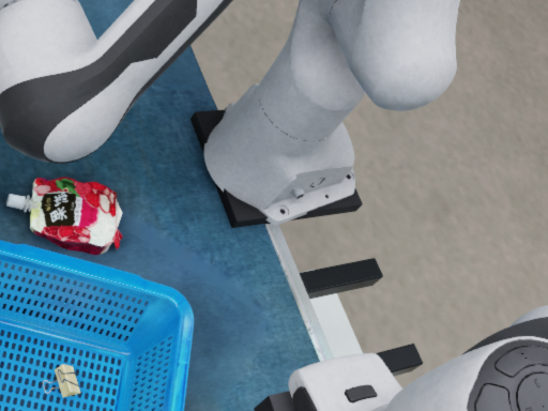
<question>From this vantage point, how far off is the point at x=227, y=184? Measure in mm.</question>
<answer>1253 mm.</answer>
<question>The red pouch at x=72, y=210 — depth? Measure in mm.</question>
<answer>1136 mm.</answer>
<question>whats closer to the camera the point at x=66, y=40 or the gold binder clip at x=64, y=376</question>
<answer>The point at x=66, y=40.</answer>
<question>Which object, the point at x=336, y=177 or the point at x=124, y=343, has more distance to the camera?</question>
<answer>The point at x=336, y=177.</answer>
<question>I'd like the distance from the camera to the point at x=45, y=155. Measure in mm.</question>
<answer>751 mm.</answer>
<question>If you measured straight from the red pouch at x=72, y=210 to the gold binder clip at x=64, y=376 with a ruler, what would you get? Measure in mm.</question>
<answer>205 mm.</answer>
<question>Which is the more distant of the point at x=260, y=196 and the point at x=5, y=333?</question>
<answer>The point at x=260, y=196.</answer>
